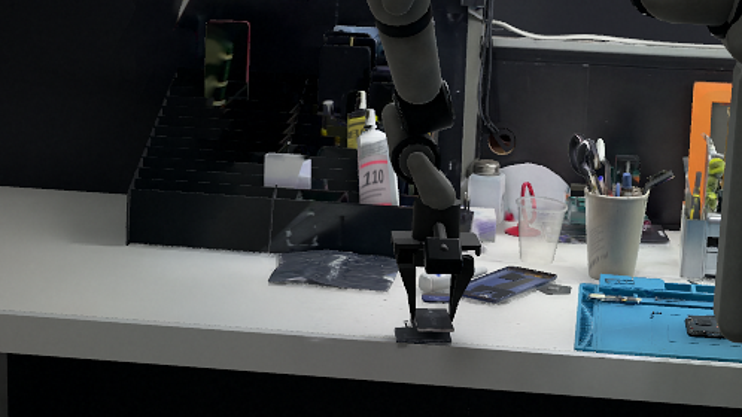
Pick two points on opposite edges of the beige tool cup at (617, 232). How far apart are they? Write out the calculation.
Real size: about 7.2 cm
Opposite edges: (587, 232), (641, 232)
Apparent size = 641 - 587 = 54 px
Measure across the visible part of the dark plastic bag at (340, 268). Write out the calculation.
Real size: about 16.1 cm
Opposite edges: (278, 263), (396, 274)
Apparent size = sqrt((396 - 278)^2 + (274 - 263)^2) = 119 px
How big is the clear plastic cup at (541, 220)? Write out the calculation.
Real size: about 10.0 cm
Opposite edges: (541, 196), (541, 264)
Apparent size = 264 - 196 = 68 px
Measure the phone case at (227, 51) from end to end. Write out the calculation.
Real size: about 11.4 cm
Opposite edges: (226, 98), (228, 21)
Apparent size = sqrt((228 - 226)^2 + (98 - 21)^2) = 77 px
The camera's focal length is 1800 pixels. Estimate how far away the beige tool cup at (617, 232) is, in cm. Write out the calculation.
Distance from the camera = focal length * real size / apparent size = 1800 * 7.2 / 54 = 240.0 cm
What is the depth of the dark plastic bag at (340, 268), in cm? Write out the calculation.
Distance from the camera = focal length * real size / apparent size = 1800 * 16.1 / 119 = 243.5 cm
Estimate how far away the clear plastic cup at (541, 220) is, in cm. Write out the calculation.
Distance from the camera = focal length * real size / apparent size = 1800 * 10.0 / 68 = 264.7 cm
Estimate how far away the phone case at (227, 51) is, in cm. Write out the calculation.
Distance from the camera = focal length * real size / apparent size = 1800 * 11.4 / 77 = 266.5 cm
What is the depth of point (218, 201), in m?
2.493
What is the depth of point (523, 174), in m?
2.727
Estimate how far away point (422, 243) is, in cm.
210.4
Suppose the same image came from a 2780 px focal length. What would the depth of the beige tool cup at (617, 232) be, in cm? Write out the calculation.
Distance from the camera = focal length * real size / apparent size = 2780 * 7.2 / 54 = 370.7 cm
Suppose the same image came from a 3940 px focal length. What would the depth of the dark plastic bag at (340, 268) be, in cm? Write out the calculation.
Distance from the camera = focal length * real size / apparent size = 3940 * 16.1 / 119 = 533.1 cm
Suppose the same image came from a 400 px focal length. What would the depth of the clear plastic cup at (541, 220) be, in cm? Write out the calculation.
Distance from the camera = focal length * real size / apparent size = 400 * 10.0 / 68 = 58.8 cm
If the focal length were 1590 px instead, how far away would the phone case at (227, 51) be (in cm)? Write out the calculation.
Distance from the camera = focal length * real size / apparent size = 1590 * 11.4 / 77 = 235.4 cm
